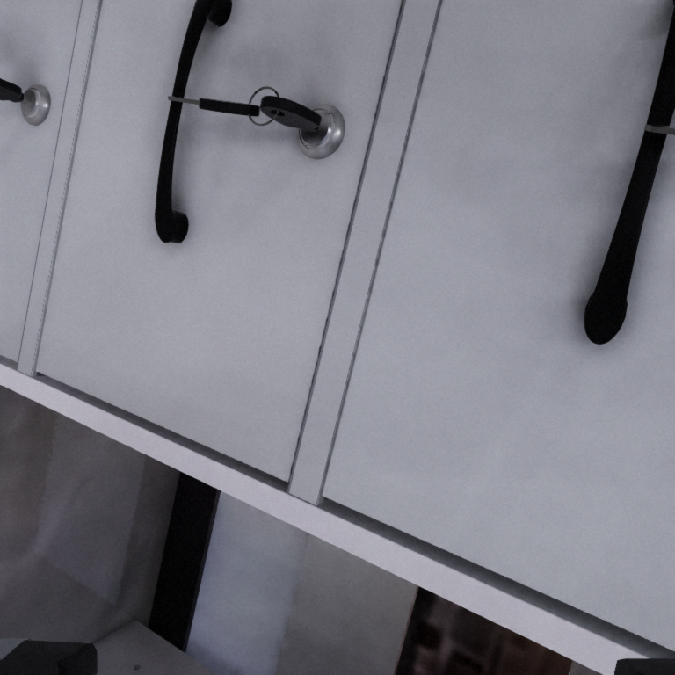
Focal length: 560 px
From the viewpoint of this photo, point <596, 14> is 7.4 inches away.
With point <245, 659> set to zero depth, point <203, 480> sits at -23.5 inches.
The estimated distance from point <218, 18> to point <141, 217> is 3.9 inches.
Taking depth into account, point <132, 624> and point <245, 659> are 7.6 inches apart.
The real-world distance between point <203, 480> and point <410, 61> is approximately 7.9 inches.
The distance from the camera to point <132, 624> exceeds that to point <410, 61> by 26.4 inches.
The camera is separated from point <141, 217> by 11.1 inches.
